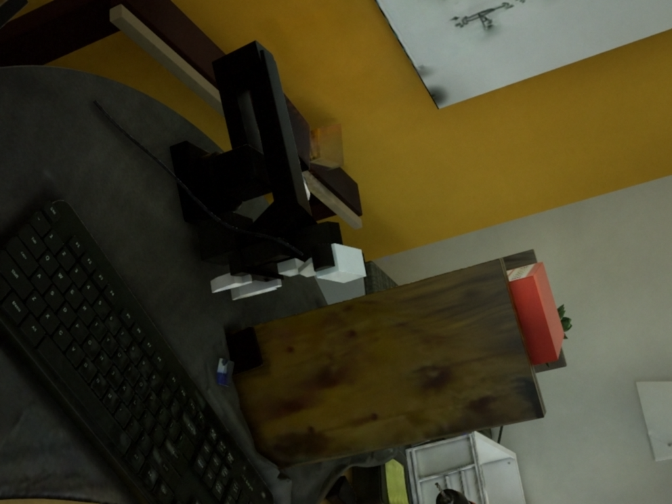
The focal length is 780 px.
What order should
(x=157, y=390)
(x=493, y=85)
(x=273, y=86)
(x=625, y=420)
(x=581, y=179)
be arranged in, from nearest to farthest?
(x=157, y=390) → (x=273, y=86) → (x=493, y=85) → (x=625, y=420) → (x=581, y=179)

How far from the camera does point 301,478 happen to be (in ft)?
3.291

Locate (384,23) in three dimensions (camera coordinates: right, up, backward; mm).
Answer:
(106, 503, -1729)

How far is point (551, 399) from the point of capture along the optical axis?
7.416 feet

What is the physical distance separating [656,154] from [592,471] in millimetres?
920

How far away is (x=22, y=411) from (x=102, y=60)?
4.255ft

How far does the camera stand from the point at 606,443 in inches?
84.58

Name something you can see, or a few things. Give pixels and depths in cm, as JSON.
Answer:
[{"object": "black keyboard", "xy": [147, 396], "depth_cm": 74.5}]

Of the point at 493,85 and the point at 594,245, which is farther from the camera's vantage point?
the point at 594,245

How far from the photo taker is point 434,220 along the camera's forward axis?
251.0cm

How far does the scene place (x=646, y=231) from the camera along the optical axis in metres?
2.340

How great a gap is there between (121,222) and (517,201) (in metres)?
1.824

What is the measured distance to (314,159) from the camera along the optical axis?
1.785m

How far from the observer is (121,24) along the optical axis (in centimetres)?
127.0

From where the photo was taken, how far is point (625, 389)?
2.184 metres

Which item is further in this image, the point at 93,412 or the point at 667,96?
the point at 667,96

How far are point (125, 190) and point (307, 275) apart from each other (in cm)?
21.6

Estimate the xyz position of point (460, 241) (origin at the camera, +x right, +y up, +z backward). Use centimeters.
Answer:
(41.2, 3.4, -259.7)
